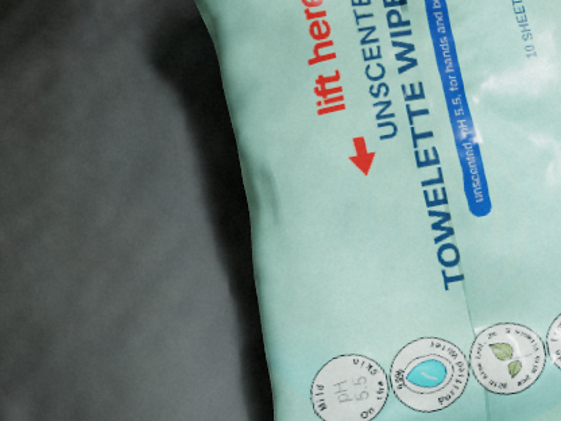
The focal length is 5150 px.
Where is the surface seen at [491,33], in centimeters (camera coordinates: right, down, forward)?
(4.0, -3.4, 98.6)

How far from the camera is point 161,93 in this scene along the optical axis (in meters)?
1.01

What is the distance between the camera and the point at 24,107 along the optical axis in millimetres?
1008

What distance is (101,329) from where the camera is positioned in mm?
999

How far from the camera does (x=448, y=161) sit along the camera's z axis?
0.98m

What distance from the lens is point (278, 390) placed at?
976 mm

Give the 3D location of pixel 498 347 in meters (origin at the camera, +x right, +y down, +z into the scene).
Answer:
(0.041, 0.026, 0.977)

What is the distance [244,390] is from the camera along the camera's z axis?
1.00 m

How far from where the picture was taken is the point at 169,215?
3.296ft

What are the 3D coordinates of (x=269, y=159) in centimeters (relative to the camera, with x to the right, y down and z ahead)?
(-0.2, -1.0, 97.6)

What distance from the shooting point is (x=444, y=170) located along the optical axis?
978 mm

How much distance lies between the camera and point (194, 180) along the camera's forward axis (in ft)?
3.30
